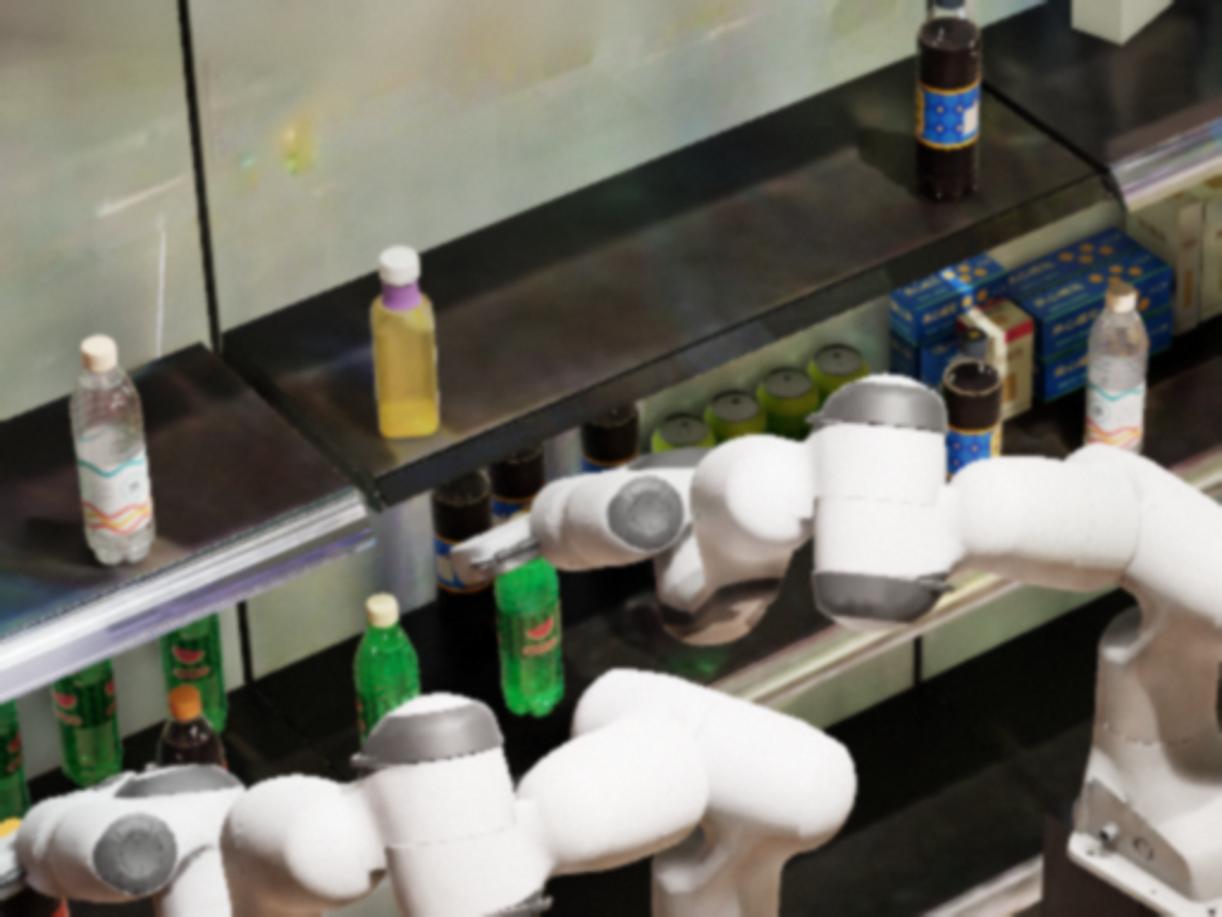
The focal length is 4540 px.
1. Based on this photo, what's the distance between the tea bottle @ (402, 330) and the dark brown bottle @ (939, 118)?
approx 63 cm
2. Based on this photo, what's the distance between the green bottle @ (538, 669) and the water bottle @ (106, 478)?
approx 63 cm
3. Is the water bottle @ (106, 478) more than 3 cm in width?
yep
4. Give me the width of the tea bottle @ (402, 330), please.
I'd put it at 6 cm.
